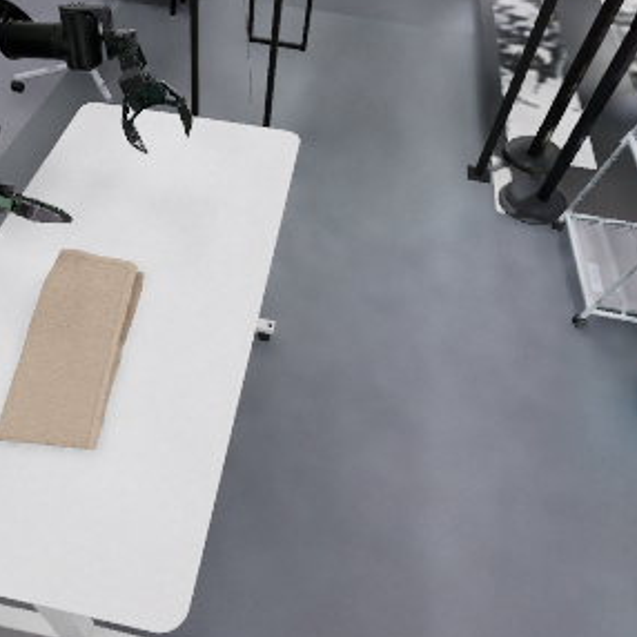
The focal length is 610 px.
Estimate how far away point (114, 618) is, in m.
0.840
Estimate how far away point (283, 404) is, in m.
1.971
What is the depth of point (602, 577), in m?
1.673
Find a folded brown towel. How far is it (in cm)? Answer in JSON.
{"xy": [85, 292], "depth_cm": 116.4}
